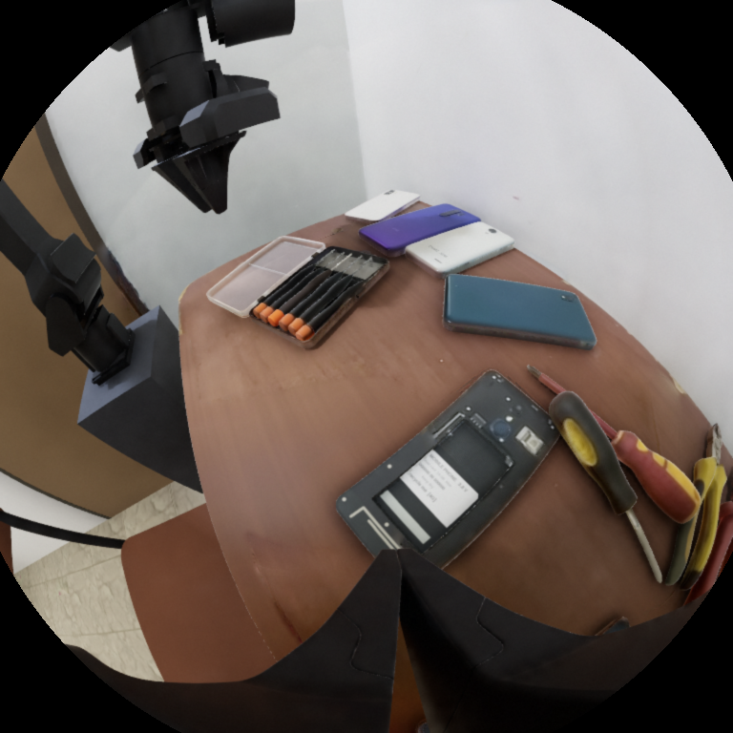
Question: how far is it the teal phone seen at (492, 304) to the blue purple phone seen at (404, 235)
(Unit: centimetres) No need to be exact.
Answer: 15 cm.

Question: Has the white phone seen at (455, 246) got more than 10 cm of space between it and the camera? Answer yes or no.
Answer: Yes.

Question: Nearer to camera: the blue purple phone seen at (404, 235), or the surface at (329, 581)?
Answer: The surface at (329, 581).

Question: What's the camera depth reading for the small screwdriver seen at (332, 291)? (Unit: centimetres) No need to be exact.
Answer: 25 cm.

